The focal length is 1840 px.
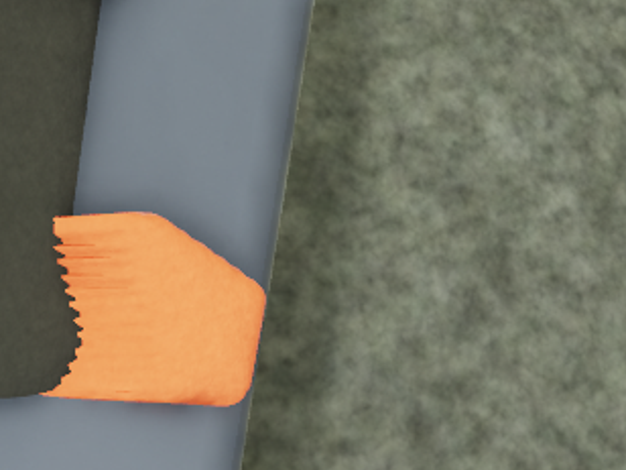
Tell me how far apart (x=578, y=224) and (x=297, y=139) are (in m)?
0.175

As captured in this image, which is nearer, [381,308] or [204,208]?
[204,208]

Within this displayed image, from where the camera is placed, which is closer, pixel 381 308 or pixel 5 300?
pixel 5 300

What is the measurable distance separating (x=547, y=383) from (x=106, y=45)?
21.12 inches

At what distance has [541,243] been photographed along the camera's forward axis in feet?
3.544

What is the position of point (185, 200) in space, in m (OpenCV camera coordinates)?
(-0.038, -0.010, 0.560)

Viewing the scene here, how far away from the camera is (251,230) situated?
0.561 m

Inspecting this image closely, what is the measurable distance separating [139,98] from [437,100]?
1.795 feet

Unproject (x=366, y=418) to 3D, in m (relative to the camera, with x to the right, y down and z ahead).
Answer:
(0.030, 0.102, 1.020)

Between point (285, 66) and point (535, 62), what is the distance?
1.835 ft

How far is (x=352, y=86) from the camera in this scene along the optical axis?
1.091m

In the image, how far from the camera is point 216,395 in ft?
1.762

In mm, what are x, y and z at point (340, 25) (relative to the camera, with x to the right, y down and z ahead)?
(16, -125, 1103)

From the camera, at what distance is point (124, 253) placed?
53.7cm

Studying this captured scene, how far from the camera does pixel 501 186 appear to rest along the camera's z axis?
1088 millimetres

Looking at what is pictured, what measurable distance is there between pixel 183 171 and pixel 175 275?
0.133 ft

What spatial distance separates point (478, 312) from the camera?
1057 millimetres

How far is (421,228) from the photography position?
106.8 centimetres

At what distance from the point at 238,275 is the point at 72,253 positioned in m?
0.049

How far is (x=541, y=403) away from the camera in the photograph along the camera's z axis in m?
1.045
